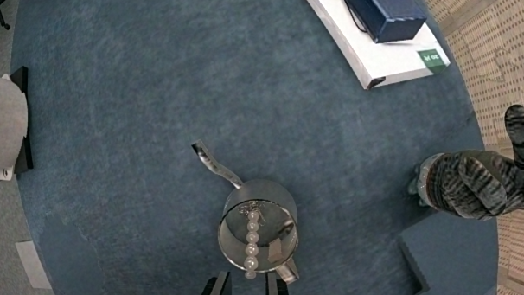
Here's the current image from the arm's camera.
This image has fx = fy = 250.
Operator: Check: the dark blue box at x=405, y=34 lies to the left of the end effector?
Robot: No
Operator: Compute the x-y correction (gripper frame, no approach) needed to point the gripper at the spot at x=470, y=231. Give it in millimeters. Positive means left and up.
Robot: -306, -34
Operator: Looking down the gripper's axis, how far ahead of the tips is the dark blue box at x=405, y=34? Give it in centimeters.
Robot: 7.4
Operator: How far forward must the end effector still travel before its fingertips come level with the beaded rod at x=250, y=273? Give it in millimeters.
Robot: 18
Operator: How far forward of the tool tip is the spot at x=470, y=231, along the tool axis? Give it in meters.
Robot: 0.107
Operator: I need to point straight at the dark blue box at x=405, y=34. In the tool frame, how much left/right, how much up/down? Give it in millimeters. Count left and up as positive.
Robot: -175, 224
